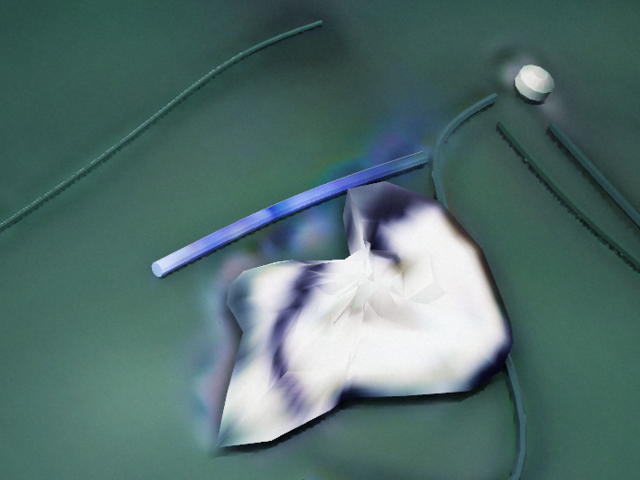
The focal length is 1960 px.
The actual distance between the spot at pixel (139, 270) and the thin blue rod seen at (231, 230) is close to 1 inch.
The distance between the camera and the small white cylinder seen at (539, 85) comes out to 19 inches.
The thin blue rod seen at (231, 230) lies at roughly 17 inches from the camera.
The spot at pixel (45, 221) and the spot at pixel (507, 168) differ in depth, and the closer of them is the spot at pixel (45, 221).
Along the camera's viewing axis, the thin dark cable seen at (608, 189) is 19 inches out.
